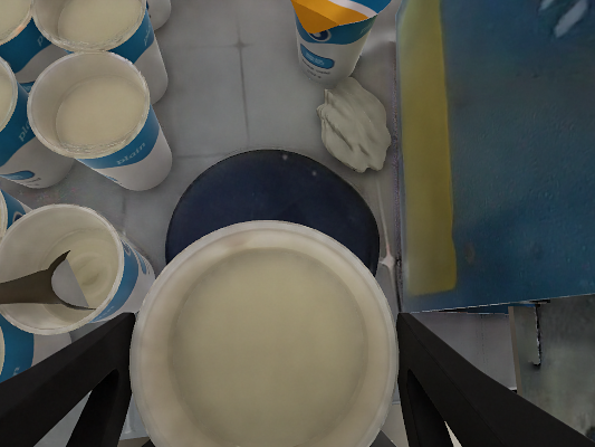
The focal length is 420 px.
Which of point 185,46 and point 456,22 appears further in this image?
point 185,46

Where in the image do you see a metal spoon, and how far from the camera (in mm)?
(46, 289), 241 mm

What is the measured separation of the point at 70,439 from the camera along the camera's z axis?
9.5cm

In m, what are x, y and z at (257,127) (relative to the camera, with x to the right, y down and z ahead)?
(-0.033, -0.078, 0.341)

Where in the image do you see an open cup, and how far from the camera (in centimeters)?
(65, 115), 26.5 centimeters

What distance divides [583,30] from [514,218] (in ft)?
0.22

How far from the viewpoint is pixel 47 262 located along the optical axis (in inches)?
10.11

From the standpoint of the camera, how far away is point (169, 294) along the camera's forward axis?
0.387ft

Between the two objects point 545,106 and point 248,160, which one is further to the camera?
point 248,160

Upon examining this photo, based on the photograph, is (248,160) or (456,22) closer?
(456,22)

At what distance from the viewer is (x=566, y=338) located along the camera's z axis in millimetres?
180

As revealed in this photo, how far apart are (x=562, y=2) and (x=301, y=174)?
0.19 meters

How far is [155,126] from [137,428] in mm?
205

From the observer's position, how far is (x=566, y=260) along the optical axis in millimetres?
131

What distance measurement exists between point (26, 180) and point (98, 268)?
0.10 meters

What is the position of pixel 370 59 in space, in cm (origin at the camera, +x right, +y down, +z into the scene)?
(6.3, -14.2, 35.9)

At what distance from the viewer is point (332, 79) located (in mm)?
344

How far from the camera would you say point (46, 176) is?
1.009ft

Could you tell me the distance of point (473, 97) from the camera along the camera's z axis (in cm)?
19.8
